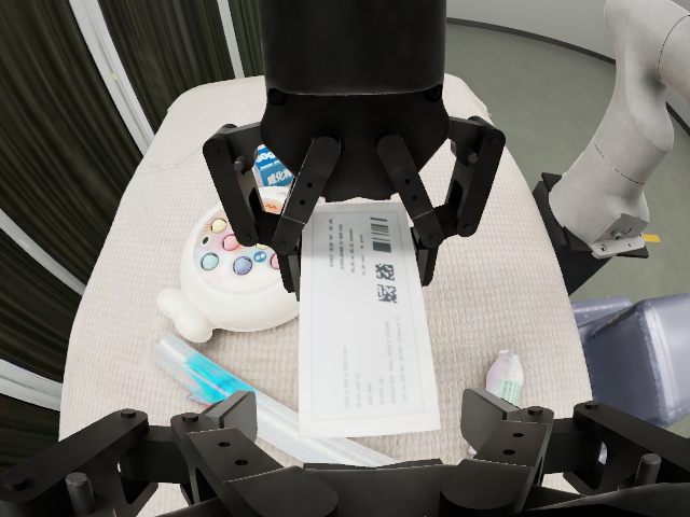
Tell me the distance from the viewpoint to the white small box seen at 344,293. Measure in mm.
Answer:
159 millimetres
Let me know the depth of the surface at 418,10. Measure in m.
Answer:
0.081 metres
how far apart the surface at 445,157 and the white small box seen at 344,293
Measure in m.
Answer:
0.452 metres
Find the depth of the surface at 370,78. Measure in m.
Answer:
0.091 metres
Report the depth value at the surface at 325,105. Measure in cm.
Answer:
12.0 centimetres
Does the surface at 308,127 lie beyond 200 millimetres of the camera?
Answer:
no
